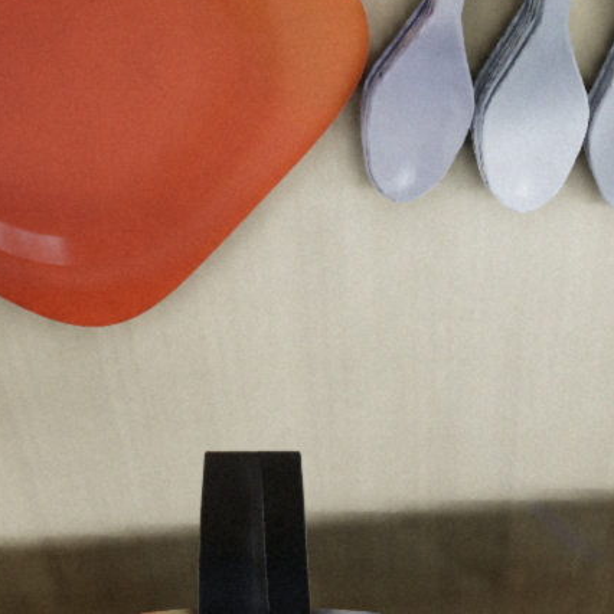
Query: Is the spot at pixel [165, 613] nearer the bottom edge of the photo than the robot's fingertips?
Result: yes
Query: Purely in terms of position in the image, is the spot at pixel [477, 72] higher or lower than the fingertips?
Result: higher
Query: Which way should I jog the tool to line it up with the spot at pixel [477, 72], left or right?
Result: right
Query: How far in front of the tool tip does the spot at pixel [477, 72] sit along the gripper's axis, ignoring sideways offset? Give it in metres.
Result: 0.21 m
